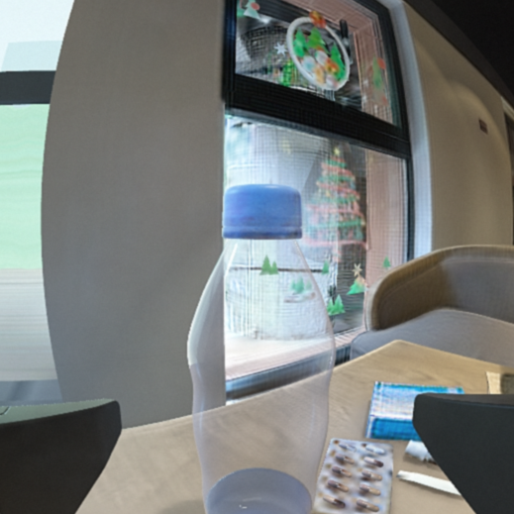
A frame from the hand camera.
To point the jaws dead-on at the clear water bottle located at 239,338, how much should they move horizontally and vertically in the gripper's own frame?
0.4 in left, 0.9 in up.
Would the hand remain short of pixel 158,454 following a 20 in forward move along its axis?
No.
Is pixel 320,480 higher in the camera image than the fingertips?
No.
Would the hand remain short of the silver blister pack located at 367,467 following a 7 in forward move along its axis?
No.
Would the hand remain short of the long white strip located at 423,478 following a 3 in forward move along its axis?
Yes.
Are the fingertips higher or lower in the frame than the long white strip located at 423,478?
Higher.
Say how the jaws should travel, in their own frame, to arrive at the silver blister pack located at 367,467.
3.6 in right, 4.6 in down, 5.6 in forward.
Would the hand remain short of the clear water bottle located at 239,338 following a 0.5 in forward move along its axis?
Yes.
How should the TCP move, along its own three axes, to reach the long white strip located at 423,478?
5.1 in right, 4.6 in down, 4.3 in forward.
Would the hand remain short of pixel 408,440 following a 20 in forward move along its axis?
No.
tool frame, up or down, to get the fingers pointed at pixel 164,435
Down.
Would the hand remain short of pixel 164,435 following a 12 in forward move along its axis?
No.
